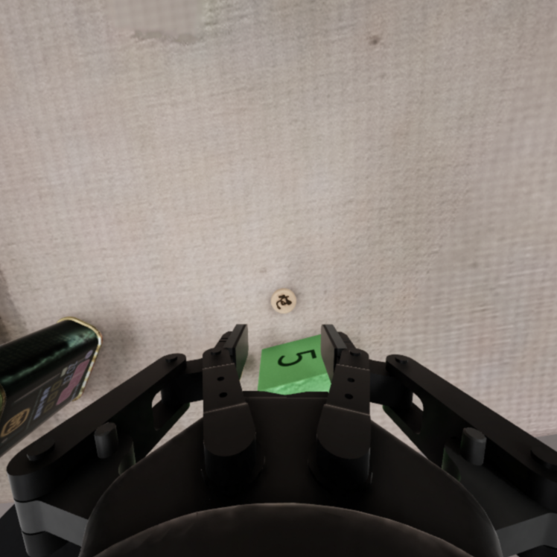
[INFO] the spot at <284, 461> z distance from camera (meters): 0.06
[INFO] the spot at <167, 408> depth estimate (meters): 0.10
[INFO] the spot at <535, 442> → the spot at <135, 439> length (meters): 0.12
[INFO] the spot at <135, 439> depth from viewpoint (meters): 0.08
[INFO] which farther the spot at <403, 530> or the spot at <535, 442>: spot at <535, 442>
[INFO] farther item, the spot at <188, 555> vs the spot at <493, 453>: spot at <493, 453>
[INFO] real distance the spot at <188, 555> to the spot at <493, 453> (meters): 0.08
